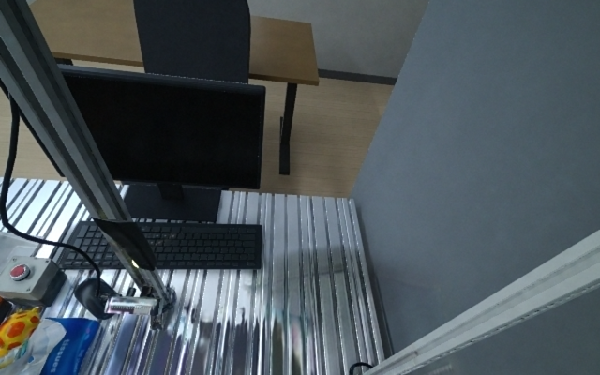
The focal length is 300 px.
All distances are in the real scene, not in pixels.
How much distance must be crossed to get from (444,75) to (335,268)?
1.690 ft

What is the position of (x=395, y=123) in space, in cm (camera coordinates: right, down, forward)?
(23.6, -16.0, 74.9)

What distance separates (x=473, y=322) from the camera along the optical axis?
32.4cm

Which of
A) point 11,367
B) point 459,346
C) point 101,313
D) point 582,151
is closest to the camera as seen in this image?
point 582,151

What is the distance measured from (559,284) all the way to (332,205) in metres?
0.711

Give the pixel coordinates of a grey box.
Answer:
(30, 277)

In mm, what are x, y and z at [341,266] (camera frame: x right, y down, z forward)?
(111, 211, 803)

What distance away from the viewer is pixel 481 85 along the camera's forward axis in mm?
460

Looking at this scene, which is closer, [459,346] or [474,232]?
[459,346]

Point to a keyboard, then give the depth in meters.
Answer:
(182,237), 0.771 meters

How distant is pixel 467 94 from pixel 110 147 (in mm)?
723

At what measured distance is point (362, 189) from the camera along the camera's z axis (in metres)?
0.961

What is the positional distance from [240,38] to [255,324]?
1045 millimetres

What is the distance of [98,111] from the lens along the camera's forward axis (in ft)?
1.975

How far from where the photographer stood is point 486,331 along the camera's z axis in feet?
0.985

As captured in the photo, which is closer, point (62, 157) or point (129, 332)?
point (62, 157)

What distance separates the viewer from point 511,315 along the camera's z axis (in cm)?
27.2

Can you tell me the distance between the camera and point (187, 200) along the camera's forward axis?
2.832 feet

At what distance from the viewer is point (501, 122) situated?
0.418 m
